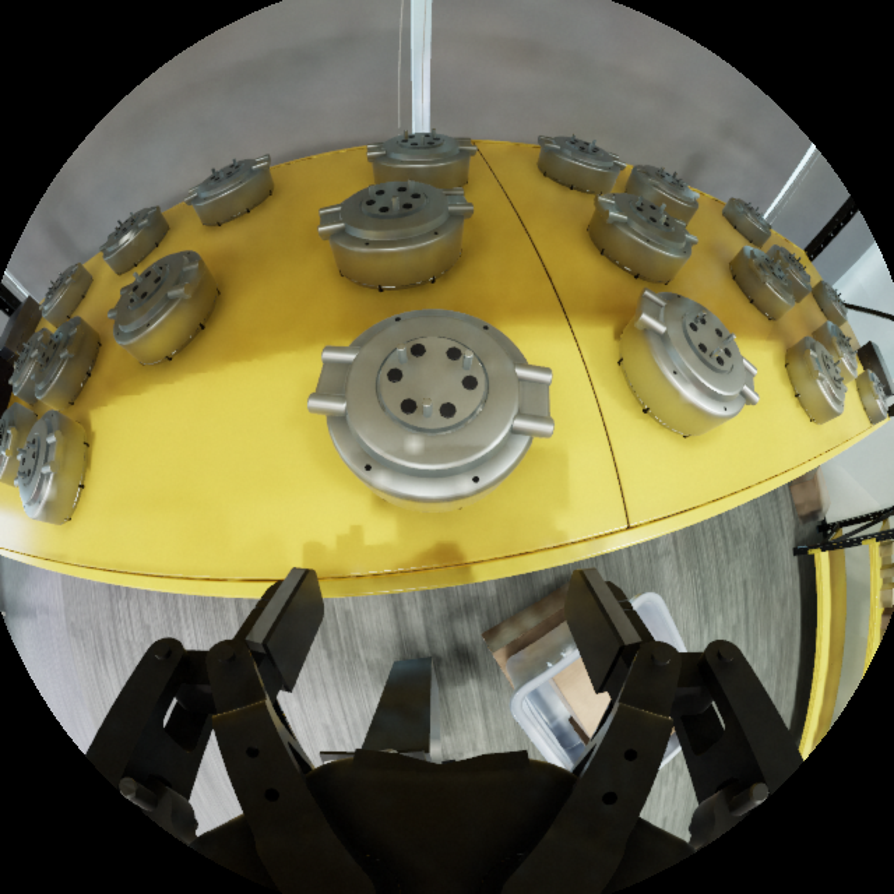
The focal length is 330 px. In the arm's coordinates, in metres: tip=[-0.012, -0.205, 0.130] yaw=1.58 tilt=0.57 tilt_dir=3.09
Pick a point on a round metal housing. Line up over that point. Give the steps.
Round metal housing: at (446, 401)
Spot straight below the gripper: (441, 575)
Gap right in the image ≈ 0.001 m
Gap up in the image ≈ 0.068 m
Image right, in the arm's axes = (cos(yaw), sin(yaw)) = (cos(1.58), sin(1.58)) = (-0.009, 1.000)
Image up, in the arm's axes = (-sin(yaw), cos(yaw)) = (-1.000, -0.009)
Move = gap right × image right + gap up × image up = 0.001 × (-0.009, 1.000) + 0.068 × (-1.000, -0.009) = (-0.068, 0.000) m
New position = tip + move = (-0.012, -0.205) + (-0.068, 0.000) = (-0.080, -0.205) m
Length of the move = √((-0.068)² + 0.000²) = 0.068 m
Lined up already (within 0.02 m)? 0.068 ≥ 0.02, so no
